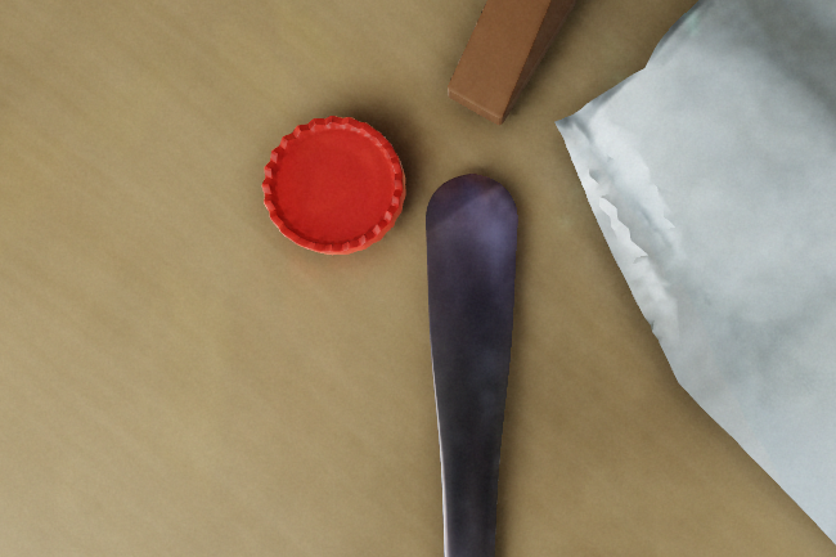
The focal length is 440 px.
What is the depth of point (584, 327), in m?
0.105
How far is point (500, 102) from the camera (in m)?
0.104
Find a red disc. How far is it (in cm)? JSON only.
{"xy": [363, 191], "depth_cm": 10.4}
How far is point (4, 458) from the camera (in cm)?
10.1
